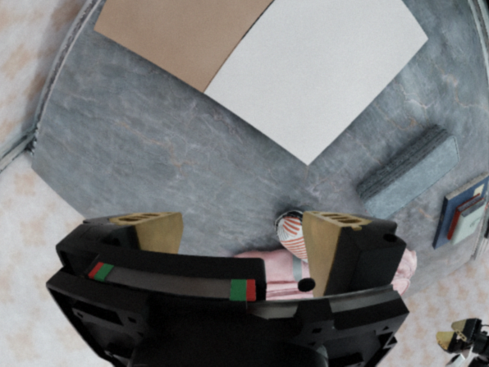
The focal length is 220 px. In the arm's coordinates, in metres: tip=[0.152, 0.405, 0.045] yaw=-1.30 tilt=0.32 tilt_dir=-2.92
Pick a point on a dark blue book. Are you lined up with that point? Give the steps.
Dark blue book: pixel (445, 216)
Going straight down, the gripper lands at: (246, 134)
Error right in the picture ≈ 0.383 m
Error up in the picture ≈ -0.143 m
Picture right, in the arm's axes = (cos(yaw), sin(yaw)) = (cos(-1.30), sin(-1.30)) = (0.267, -0.964)
Picture up, in the arm's axes = (-sin(yaw), cos(yaw)) = (0.964, 0.267)
Move = error right × picture right + error up × picture up = 0.383 × (0.267, -0.964) + (-0.143) × (0.964, 0.267) = (-0.036, -0.407) m
Goal = tip + move = (0.152, 0.405) + (-0.036, -0.407) = (0.116, -0.002) m
Distance to move = √((-0.036)² + (-0.407)²) = 0.409 m
Lined up (within 0.02 m)? 0.409 ≥ 0.02, so no
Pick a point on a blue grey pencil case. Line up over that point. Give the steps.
Blue grey pencil case: pixel (411, 182)
Going straight down, the gripper lands at: (246, 134)
Error right in the picture ≈ 0.212 m
Error up in the picture ≈ -0.040 m
Picture right, in the arm's axes = (cos(yaw), sin(yaw)) = (cos(-1.30), sin(-1.30)) = (0.267, -0.964)
Picture up, in the arm's axes = (-sin(yaw), cos(yaw)) = (0.964, 0.267)
Move = error right × picture right + error up × picture up = 0.212 × (0.267, -0.964) + (-0.040) × (0.964, 0.267) = (0.018, -0.215) m
Goal = tip + move = (0.152, 0.405) + (0.018, -0.215) = (0.170, 0.190) m
Distance to move = √(0.018² + (-0.215)²) = 0.216 m
Already lined up (within 0.02 m)? 0.216 ≥ 0.02, so no
